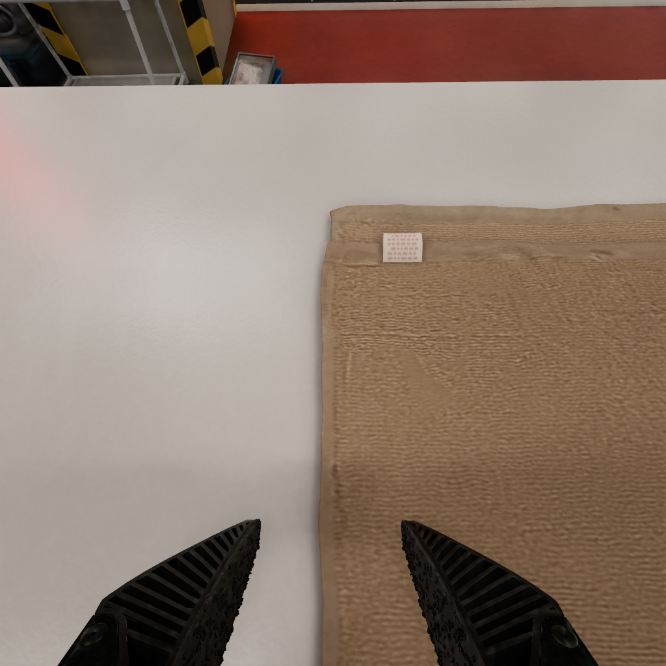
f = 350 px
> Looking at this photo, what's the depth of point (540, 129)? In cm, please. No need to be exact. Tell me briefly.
Its depth is about 31 cm.
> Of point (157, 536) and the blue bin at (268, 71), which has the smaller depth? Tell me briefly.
It looks like point (157, 536) is nearer.
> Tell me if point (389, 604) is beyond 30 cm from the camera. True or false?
False
